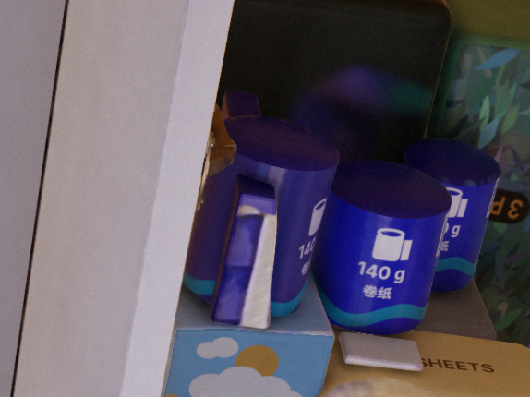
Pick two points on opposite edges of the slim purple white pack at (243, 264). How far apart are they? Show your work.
Actual size ≈ 11.9 cm
Edges: (239, 325), (249, 178)
Apparent size = √((249 − 239)² + (325 − 178)²) = 147 px
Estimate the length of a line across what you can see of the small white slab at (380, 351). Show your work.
Actual size ≈ 6.5 cm
Edges: (340, 347), (419, 356)
Apparent size = √((419 − 340)² + (356 − 347)²) = 80 px
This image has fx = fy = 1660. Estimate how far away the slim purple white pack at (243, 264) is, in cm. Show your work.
Distance from the camera = focal length × actual size ÷ apparent size = 1660 × 11.9 ÷ 147 = 134.4 cm
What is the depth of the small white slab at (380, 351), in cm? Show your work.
Distance from the camera = focal length × actual size ÷ apparent size = 1660 × 6.5 ÷ 80 = 134.9 cm
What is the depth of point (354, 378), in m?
1.32
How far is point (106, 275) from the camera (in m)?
1.23
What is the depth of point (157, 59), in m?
1.16
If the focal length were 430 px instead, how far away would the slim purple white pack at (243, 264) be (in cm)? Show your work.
Distance from the camera = focal length × actual size ÷ apparent size = 430 × 11.9 ÷ 147 = 34.8 cm
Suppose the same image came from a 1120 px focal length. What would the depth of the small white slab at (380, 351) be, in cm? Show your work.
Distance from the camera = focal length × actual size ÷ apparent size = 1120 × 6.5 ÷ 80 = 91.0 cm
